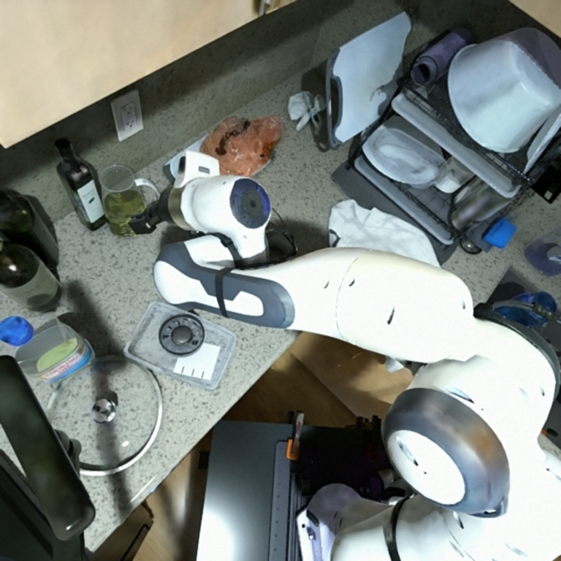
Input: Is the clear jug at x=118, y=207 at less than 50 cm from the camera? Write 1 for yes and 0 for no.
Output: 0
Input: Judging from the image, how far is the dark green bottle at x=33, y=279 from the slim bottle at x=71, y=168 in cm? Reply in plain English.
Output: Taking depth into account, the dark green bottle at x=33, y=279 and the slim bottle at x=71, y=168 are 23.3 cm apart.
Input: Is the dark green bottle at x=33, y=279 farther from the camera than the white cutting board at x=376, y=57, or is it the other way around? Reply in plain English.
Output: Seen from the camera, of the dark green bottle at x=33, y=279 and the white cutting board at x=376, y=57 the further one is the white cutting board.
